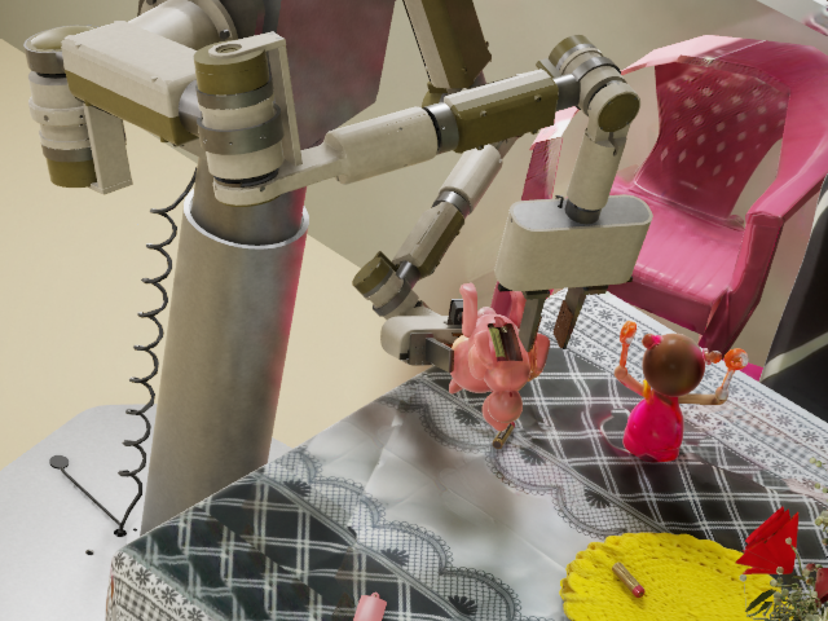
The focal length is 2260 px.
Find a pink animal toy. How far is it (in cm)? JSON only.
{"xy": [502, 381], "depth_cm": 249.5}
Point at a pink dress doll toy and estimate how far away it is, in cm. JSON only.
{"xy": [655, 424], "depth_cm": 279.9}
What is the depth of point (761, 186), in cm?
371.2
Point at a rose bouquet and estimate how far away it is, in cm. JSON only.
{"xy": [770, 550], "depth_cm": 244.7}
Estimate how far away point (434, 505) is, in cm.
268.6
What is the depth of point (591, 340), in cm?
301.3
